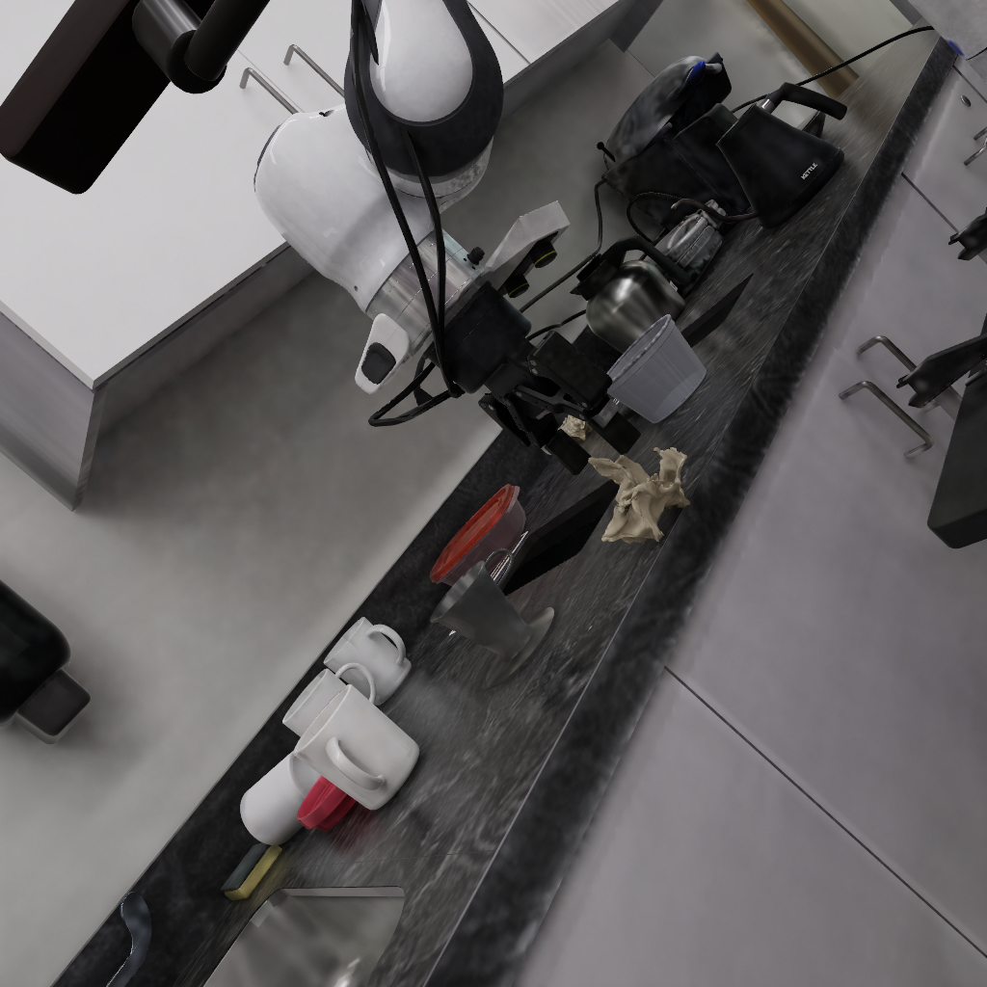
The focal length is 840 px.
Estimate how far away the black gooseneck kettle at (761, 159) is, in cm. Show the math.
True span ≈ 16.3 cm
Opposite edges: (727, 130), (809, 201)
Span in the image = sqrt((809 - 727)^2 + (201 - 130)^2) = 108 px
Distance = focal length * true span / span in the image = 840 * 16.3 / 108 = 126.8 cm
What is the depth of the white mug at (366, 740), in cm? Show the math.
True span ≈ 7.4 cm
Opposite edges: (333, 783), (386, 716)
Span in the image = sqrt((386 - 333)^2 + (783 - 716)^2) = 85 px
Distance = focal length * true span / span in the image = 840 * 7.4 / 85 = 73.1 cm
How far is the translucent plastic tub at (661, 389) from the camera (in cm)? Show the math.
True span ≈ 9.8 cm
Opposite edges: (625, 405), (687, 343)
Span in the image = sqrt((687 - 625)^2 + (405 - 343)^2) = 88 px
Distance = focal length * true span / span in the image = 840 * 9.8 / 88 = 93.5 cm
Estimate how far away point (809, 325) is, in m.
0.877
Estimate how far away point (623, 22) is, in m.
2.047
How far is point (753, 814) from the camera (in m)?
0.616
